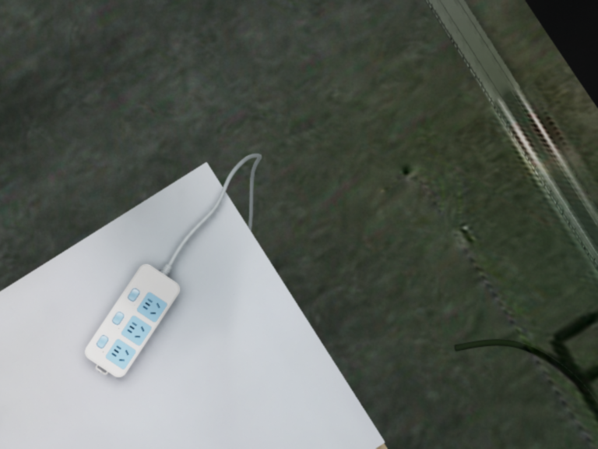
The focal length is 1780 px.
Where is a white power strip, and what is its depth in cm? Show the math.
Location: (145, 298)
Edges: (114, 305), (153, 331)
Size in the image = √((153 − 114)² + (331 − 305)²) = 47 px
True size ≈ 7.0 cm
Distance = focal length × true size / size in the image = 1780 × 7.0 / 47 = 265.1 cm
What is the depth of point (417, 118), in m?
3.451
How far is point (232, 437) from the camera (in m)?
2.668
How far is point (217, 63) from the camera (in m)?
3.446
